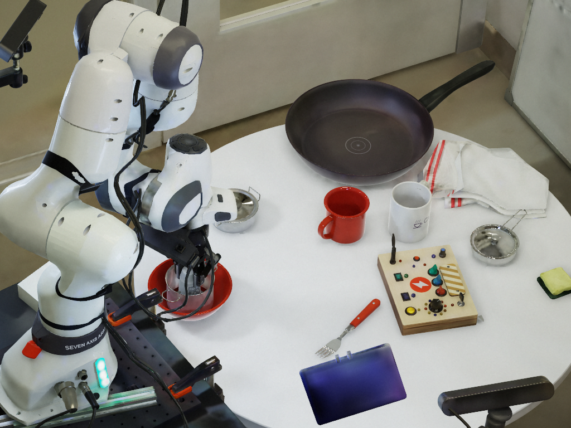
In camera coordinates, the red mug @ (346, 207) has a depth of 3.68 m.
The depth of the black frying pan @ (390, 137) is 3.88 m.
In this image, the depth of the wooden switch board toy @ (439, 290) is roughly 3.51 m.
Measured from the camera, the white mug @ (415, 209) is 3.59 m away.
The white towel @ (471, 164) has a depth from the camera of 3.80 m.
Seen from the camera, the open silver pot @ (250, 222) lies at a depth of 3.66 m.
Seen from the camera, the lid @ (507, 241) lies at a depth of 3.63 m.
